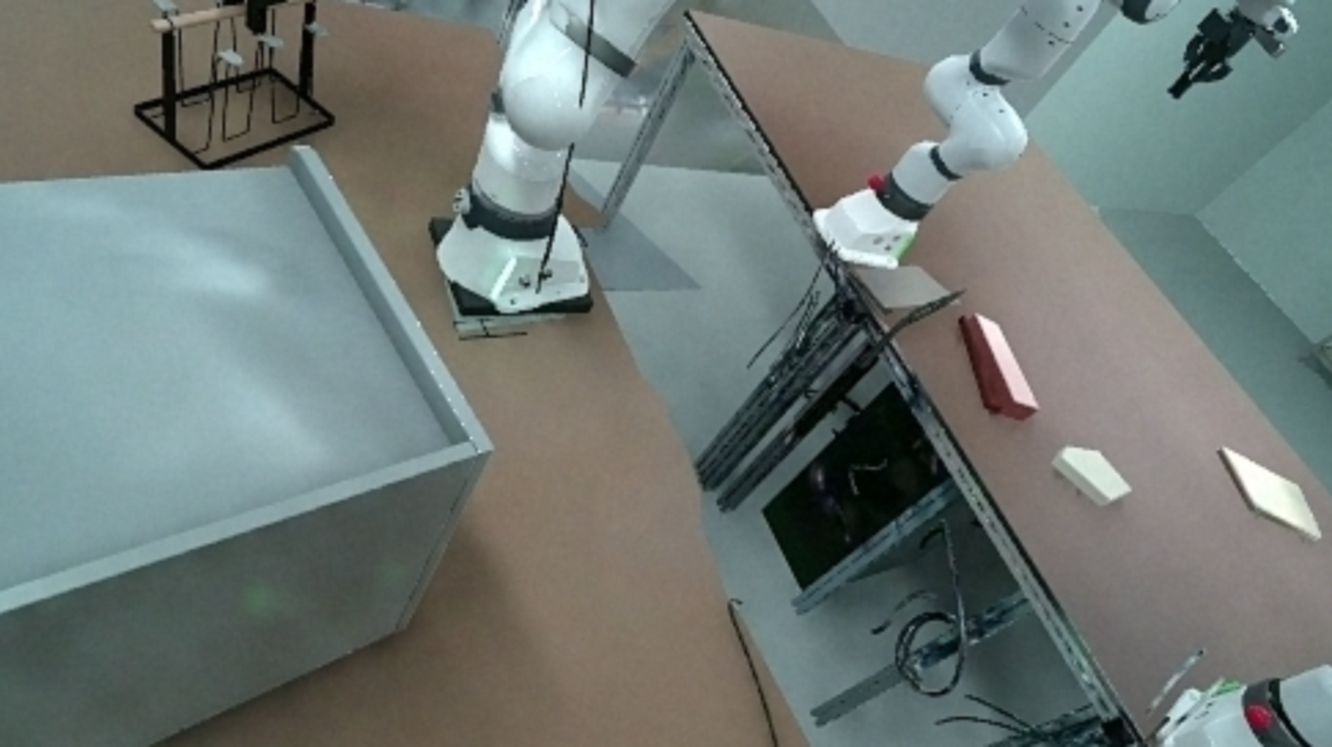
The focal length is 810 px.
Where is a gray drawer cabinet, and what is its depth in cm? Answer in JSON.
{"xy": [83, 402], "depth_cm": 52.9}
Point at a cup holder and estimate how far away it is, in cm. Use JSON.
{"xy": [232, 56], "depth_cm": 101.1}
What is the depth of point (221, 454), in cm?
54.9
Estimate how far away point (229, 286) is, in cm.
62.7
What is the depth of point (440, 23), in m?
1.545
